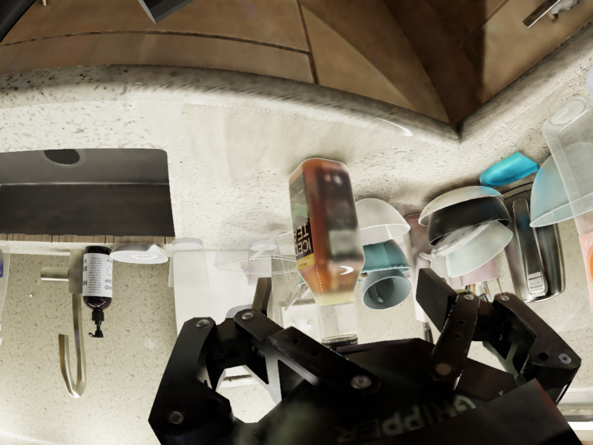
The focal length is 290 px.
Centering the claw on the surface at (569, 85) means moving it 10.3 in right and 6.8 in up.
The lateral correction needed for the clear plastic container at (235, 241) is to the left.
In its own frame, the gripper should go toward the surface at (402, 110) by 3.5 in right and 4.9 in up.
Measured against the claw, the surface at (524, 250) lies right.
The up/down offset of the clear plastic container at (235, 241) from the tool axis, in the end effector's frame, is 2.3 in down.
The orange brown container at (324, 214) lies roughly 5.0 in from the fingertips.
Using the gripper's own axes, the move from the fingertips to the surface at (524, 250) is 15.2 in right, 2.7 in down and 8.4 in forward.
